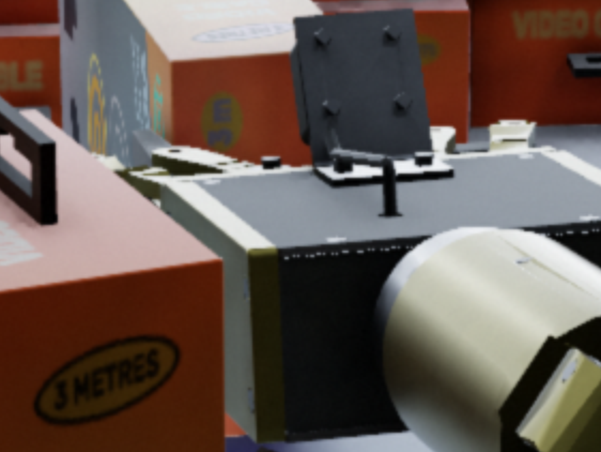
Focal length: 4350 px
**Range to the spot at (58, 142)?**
847 mm.

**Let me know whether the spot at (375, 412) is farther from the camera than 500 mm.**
Yes.

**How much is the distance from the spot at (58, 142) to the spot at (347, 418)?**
85 mm.

